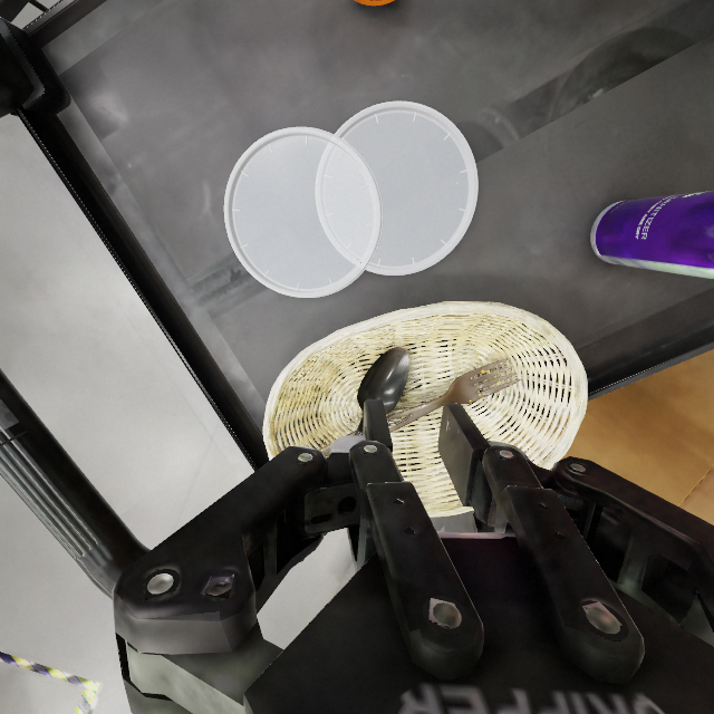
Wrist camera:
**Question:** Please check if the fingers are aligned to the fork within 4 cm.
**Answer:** Nope.

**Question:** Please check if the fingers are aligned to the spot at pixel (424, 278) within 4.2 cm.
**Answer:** Nope.

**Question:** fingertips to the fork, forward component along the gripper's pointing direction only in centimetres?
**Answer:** 16.0 cm.

